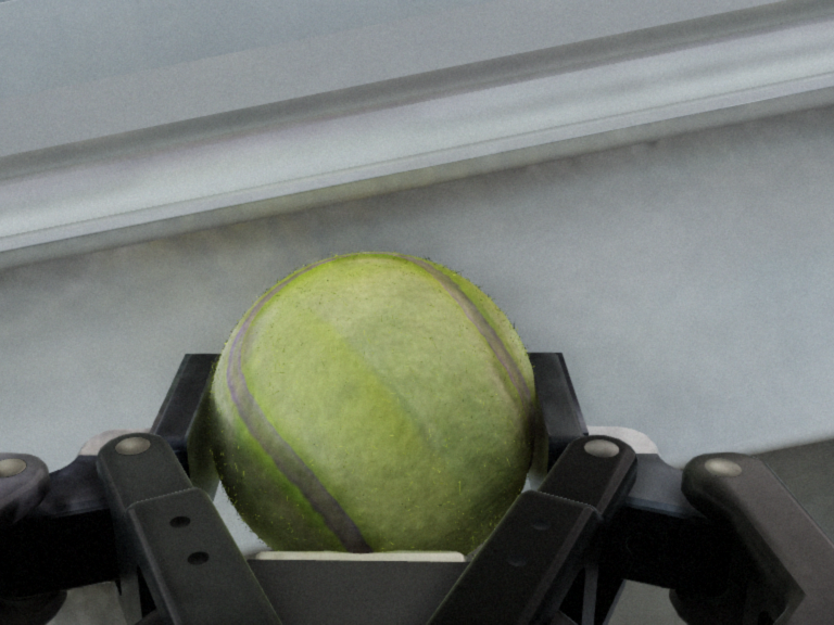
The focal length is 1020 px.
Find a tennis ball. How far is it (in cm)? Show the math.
Pixel: (424, 445)
Edges: (209, 399), (535, 405)
Span in pixels = sqrt((535 - 209)^2 + (405 - 399)^2) = 326 px
True span: about 5.9 cm
Depth = focal length * true span / span in pixels = 1020 * 5.9 / 326 = 18.5 cm
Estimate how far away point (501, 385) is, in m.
0.180
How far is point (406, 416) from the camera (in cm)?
17.0
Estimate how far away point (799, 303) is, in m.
0.256
